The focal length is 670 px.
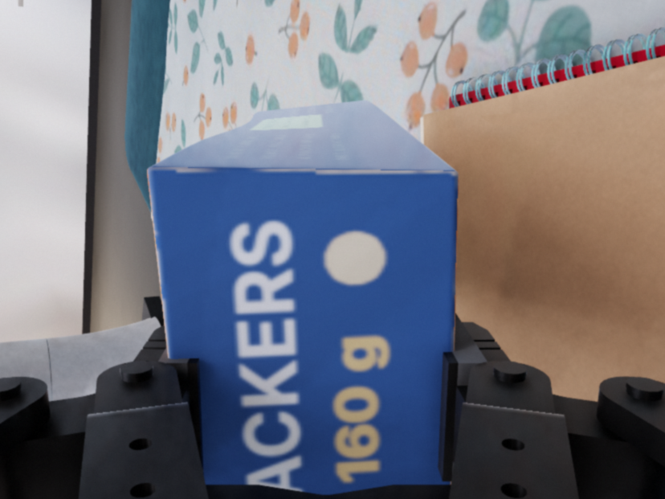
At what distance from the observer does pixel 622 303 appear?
236mm

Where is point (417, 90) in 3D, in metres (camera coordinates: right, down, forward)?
(0.047, -0.088, 0.370)

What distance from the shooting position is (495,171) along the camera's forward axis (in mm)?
290

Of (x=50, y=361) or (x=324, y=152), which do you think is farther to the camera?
(x=50, y=361)

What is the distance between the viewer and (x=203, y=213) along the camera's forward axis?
0.107 metres

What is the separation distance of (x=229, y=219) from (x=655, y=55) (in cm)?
18.8

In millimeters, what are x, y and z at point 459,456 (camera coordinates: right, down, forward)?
(14, 22, 71)

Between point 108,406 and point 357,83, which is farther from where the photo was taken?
point 357,83

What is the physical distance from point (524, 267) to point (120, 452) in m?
0.230

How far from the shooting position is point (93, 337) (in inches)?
33.43

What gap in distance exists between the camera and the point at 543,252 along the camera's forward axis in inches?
10.53

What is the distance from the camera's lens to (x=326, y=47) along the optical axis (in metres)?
0.460

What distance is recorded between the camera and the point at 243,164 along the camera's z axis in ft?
0.361

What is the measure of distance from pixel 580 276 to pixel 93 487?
0.723 ft

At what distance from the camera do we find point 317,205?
10.8 centimetres

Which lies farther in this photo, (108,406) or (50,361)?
(50,361)

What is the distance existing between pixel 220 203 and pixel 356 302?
28 millimetres
